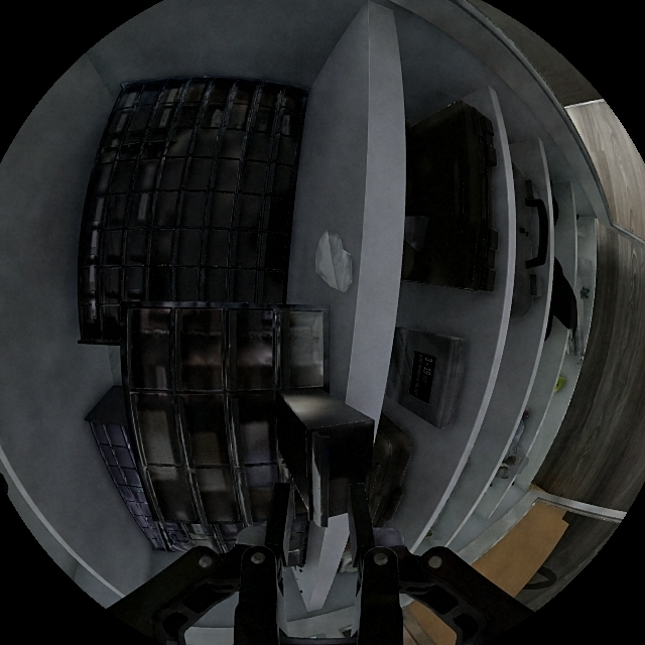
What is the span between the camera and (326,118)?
0.245 meters

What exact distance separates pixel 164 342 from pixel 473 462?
0.690 meters

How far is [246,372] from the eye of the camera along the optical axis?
0.643 ft

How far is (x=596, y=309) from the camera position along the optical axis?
55.7 cm

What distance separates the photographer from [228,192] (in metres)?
0.345

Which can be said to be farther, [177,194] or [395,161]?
[177,194]

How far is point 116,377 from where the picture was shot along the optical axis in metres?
0.467

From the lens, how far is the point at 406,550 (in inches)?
2.37

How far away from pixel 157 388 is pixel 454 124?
499 millimetres

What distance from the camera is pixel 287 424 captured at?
24.0 centimetres

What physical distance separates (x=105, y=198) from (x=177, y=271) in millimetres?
201

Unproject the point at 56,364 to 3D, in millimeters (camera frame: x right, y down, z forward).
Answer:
(-455, 72, 243)

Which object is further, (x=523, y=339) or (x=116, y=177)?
(x=523, y=339)

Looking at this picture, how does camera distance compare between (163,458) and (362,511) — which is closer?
(362,511)

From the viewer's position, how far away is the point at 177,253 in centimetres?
33.2

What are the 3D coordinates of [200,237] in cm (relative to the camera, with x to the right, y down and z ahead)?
(-19.2, -13.4, 34.0)

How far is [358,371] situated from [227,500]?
17.6 cm
